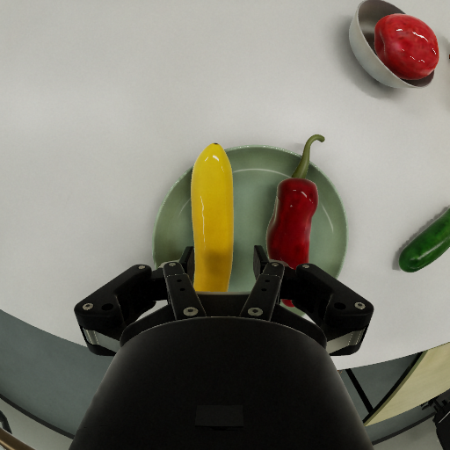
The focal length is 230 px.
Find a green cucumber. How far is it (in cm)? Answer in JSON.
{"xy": [437, 243], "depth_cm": 20.4}
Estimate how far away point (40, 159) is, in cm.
20.9
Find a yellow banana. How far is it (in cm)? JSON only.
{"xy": [214, 224], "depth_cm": 18.7}
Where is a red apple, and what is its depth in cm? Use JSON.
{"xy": [410, 53], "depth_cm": 12.6}
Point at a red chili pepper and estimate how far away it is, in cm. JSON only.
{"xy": [303, 197], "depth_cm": 17.4}
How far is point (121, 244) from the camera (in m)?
0.237
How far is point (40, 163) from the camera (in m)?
0.211
